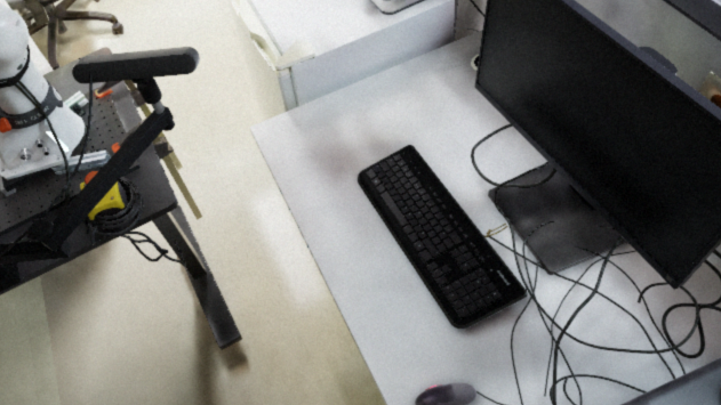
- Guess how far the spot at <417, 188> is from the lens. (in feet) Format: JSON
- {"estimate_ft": 4.5}
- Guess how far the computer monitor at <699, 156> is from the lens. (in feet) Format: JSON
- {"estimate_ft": 2.8}
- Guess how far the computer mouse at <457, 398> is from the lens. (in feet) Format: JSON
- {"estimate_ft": 3.6}
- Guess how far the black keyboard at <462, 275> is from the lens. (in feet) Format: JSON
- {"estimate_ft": 4.1}
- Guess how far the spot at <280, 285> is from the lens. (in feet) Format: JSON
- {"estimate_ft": 6.7}
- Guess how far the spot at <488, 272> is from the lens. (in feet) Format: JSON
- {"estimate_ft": 4.1}
